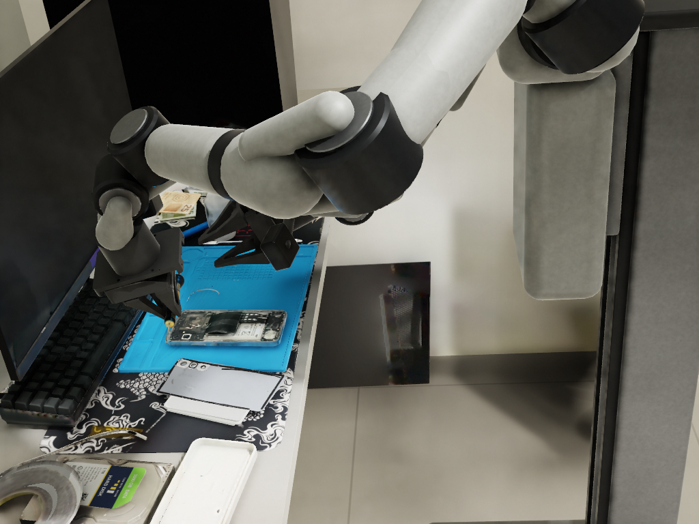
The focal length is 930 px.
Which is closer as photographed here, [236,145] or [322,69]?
[236,145]

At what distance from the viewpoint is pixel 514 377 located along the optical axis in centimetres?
239.3

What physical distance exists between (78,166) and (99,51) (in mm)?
197

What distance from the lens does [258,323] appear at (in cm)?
131.2

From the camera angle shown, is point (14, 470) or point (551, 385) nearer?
point (14, 470)

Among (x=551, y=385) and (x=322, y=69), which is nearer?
(x=322, y=69)

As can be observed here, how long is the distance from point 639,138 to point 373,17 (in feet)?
3.594

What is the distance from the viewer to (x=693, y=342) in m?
1.168

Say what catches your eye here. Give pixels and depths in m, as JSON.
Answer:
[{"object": "white box", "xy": [189, 407], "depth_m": 1.170}, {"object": "disassembled phone", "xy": [264, 329], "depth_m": 1.298}, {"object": "grey tape roll", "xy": [42, 475], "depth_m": 1.068}, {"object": "grey phone back cover", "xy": [196, 381], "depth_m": 1.210}, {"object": "phone case", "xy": [192, 495], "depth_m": 1.045}]

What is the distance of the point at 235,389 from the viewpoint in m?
1.189

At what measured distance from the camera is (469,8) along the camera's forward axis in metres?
0.739

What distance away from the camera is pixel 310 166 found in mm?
712

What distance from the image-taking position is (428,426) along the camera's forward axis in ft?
7.429

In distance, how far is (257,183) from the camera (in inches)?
29.45

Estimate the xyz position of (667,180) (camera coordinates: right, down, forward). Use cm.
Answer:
(36.2, -9.3, 105.2)

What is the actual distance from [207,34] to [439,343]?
114.7 cm

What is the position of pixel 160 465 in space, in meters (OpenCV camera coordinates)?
(-0.219, 0.236, 1.073)

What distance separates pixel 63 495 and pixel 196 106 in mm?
889
